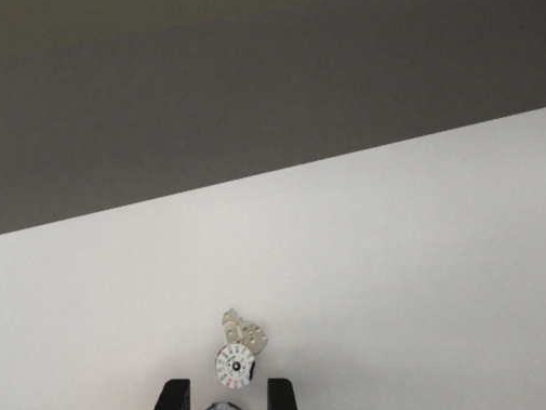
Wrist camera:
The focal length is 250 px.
Query: Work out how far the white day disc @ (231,360) is from the camera's viewpoint. (in inches)
Result: 4.0 inches.
Query: What's the depth of the train bridge @ (255,344) in this frame in inches?
Result: 4.2 inches.
Query: what is distance of the spot at (230,323) to the camera
(in inches)
Result: 4.2 inches.
Query: If I'm looking through this camera, how far away is the spot at (275,409) in inches?
Result: 2.7 inches.
Query: Q: distance between the train bridge @ (255,344) and the spot at (234,356) in inches?
Result: 0.4 inches.
Query: The spot at (255,338) to the white day disc @ (231,360), how far in inches?
Result: 0.5 inches.
Query: Give me the depth of the spot at (255,338). (in inches)
Result: 4.2 inches.
Query: For this image, determine the depth of the spot at (273,384). (in inches)
Result: 3.1 inches.
